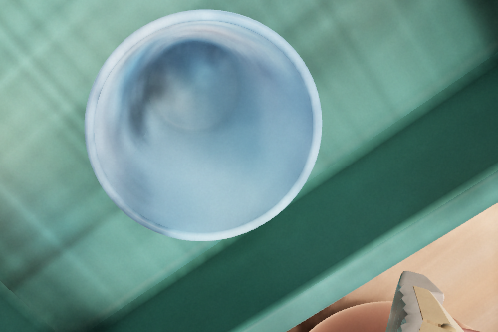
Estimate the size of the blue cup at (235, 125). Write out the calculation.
True size ~ 7.8 cm
Opposite edges: (84, 125), (321, 125)
Size in pixels = 321 - 84 = 237 px
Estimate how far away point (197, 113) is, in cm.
24.8
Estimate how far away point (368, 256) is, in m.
0.196
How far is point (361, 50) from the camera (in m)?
0.241
